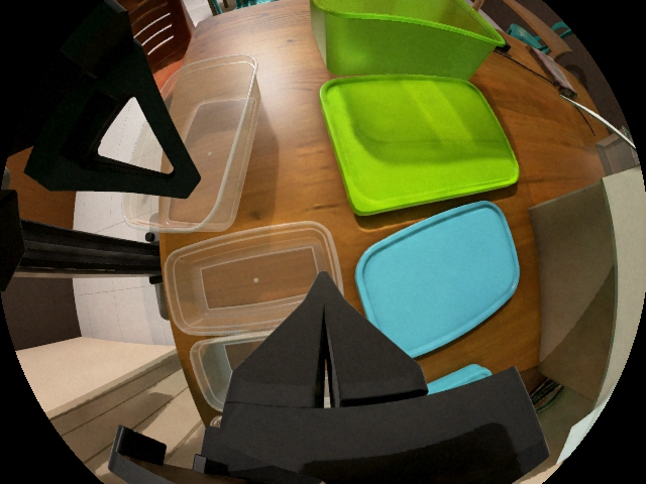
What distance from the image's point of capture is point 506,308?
19.0 centimetres

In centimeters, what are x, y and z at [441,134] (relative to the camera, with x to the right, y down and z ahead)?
(12.8, -11.6, 20.1)

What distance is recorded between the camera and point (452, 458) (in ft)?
0.075

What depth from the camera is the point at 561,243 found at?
15.3 centimetres

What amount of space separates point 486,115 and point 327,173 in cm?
23.2

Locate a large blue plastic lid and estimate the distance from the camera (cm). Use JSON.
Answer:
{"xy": [400, 290], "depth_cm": 18.7}

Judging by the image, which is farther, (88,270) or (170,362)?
(170,362)

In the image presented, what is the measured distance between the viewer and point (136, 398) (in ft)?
1.183

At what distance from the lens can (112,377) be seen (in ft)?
1.449

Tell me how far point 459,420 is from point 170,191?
0.136m

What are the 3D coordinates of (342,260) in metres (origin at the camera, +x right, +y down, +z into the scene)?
(0.017, 0.016, 0.194)

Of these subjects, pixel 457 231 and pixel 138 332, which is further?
pixel 138 332

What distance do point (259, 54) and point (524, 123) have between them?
0.411m

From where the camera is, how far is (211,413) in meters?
0.174

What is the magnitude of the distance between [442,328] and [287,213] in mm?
182

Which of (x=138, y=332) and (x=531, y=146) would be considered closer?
(x=531, y=146)

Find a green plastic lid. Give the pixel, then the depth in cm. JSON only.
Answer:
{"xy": [450, 137], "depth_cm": 20.0}

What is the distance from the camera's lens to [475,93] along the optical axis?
211 millimetres

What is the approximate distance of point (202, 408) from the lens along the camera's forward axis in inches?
6.87
